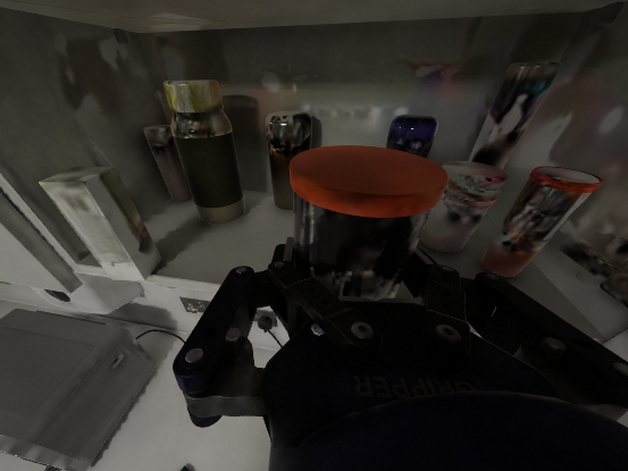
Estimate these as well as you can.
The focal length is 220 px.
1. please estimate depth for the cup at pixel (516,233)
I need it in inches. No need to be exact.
Roughly 10 in from the viewpoint.
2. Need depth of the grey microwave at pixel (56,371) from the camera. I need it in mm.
I'd say 508 mm.
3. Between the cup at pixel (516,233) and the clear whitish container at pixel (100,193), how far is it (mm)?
I get 400 mm.
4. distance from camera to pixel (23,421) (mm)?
Roughly 424 mm.
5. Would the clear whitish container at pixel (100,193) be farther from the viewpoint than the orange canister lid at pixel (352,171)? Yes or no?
Yes
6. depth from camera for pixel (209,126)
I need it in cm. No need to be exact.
Roughly 27 cm from the viewpoint.
